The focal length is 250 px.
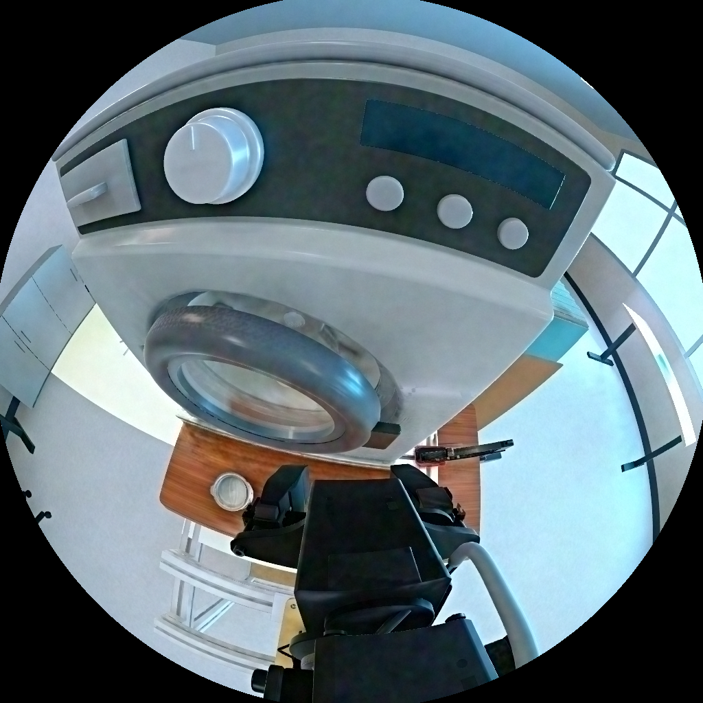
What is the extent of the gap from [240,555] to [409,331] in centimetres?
13.8

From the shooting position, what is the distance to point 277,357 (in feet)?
0.446

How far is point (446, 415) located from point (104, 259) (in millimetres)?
324

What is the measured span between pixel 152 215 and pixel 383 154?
0.456 feet

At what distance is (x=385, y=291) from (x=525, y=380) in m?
0.538

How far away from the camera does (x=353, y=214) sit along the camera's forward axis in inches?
4.00

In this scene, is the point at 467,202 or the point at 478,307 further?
the point at 478,307

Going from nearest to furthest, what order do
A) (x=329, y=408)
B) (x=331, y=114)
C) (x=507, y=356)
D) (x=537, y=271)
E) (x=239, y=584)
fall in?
(x=331, y=114)
(x=537, y=271)
(x=507, y=356)
(x=329, y=408)
(x=239, y=584)

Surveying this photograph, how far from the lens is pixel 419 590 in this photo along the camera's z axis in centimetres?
2.8

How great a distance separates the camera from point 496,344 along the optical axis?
134mm

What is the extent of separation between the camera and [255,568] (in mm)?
640

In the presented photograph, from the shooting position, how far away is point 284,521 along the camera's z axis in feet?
0.284

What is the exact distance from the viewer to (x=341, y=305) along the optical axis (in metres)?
0.129

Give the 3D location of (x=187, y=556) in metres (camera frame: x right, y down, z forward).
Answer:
(-0.285, 0.355, 0.252)

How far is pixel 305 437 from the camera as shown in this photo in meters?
0.282

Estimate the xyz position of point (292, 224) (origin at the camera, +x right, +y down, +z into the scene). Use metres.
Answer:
(-0.030, -0.064, 0.111)

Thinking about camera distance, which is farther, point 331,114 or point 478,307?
point 478,307
